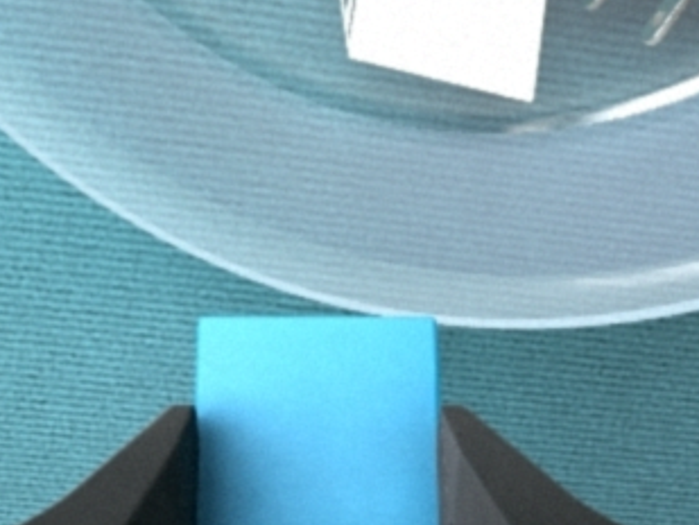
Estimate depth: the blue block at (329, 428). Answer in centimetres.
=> approx. 12.5 centimetres
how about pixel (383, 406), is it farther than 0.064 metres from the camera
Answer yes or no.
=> yes
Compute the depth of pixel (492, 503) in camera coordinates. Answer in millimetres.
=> approx. 90 millimetres
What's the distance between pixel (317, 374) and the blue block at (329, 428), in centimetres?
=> approx. 0.7 centimetres
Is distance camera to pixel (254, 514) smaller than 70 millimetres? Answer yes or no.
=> no
